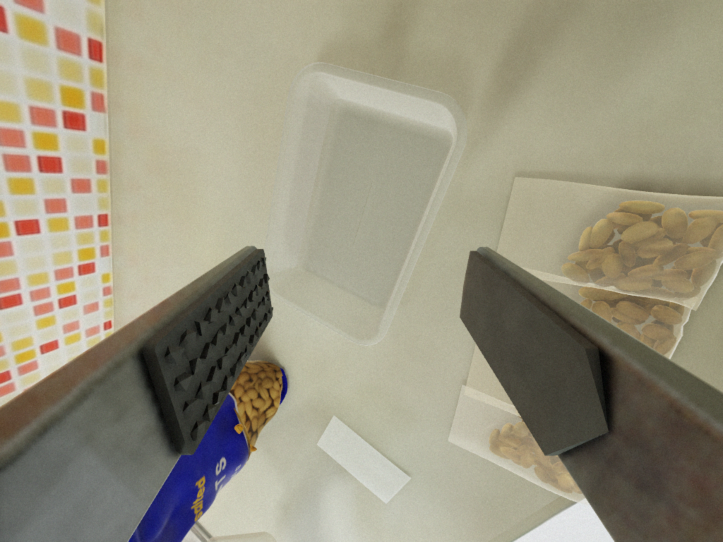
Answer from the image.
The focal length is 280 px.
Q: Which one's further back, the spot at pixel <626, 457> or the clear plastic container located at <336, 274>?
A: the clear plastic container located at <336, 274>
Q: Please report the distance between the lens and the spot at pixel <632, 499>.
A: ~37 mm
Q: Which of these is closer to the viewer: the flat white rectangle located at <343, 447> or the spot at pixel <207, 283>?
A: the spot at pixel <207, 283>
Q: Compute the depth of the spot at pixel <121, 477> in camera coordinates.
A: ~38 mm
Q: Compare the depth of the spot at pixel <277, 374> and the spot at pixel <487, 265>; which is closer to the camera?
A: the spot at pixel <487, 265>
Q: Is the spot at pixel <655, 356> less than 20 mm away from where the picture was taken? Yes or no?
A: no
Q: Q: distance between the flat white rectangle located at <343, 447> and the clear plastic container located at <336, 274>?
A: ~201 mm
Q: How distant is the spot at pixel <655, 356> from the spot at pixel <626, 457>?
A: ~14 mm
